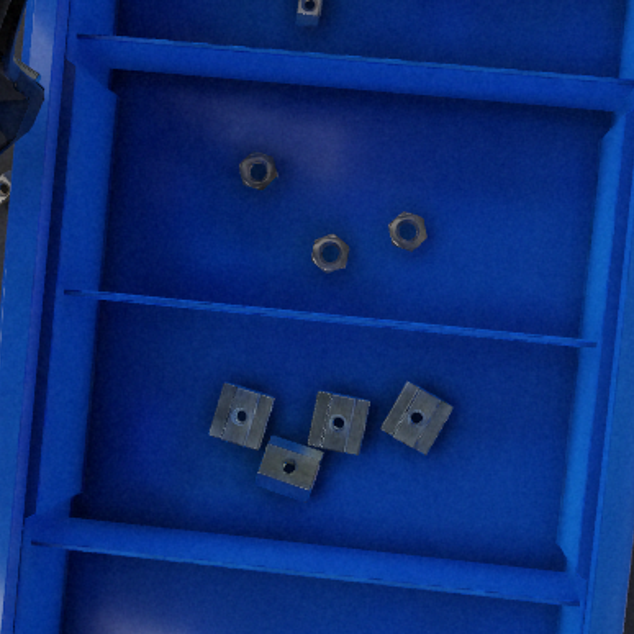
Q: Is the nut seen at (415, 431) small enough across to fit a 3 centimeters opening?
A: yes
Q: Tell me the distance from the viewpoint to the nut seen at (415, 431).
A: 55.8 centimeters
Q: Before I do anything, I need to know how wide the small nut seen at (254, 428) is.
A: 1.9 centimeters
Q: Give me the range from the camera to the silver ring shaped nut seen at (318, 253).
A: 56.3 centimeters
